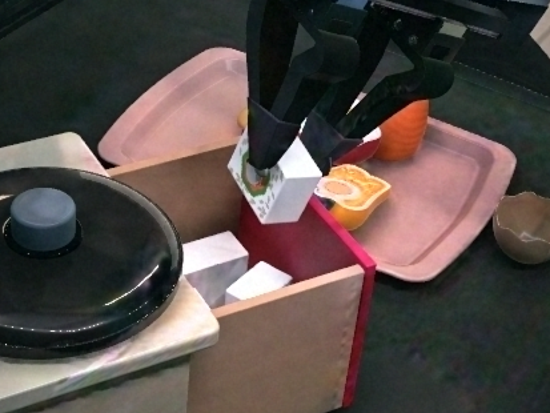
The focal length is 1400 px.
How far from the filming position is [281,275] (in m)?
0.676

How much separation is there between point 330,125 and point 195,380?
0.406ft

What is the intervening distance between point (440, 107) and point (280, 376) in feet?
1.048

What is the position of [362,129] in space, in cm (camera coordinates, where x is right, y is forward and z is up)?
(3.7, 59.8, 3.3)

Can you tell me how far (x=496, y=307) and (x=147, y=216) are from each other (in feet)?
0.790

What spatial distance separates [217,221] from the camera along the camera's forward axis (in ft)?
2.326

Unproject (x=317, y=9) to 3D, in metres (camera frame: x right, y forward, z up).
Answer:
(0.016, 0.538, 0.075)

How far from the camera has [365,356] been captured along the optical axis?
0.711 metres

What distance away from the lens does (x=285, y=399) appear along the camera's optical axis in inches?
25.26

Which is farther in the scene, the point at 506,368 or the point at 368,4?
the point at 506,368

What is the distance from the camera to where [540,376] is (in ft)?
2.329

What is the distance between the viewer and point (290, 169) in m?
0.588

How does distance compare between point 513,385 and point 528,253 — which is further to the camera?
point 528,253

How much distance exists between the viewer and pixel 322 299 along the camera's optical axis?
0.613 meters

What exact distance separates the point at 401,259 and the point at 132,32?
0.906 ft

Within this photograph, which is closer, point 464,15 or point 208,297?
point 464,15

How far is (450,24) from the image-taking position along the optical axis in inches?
22.63
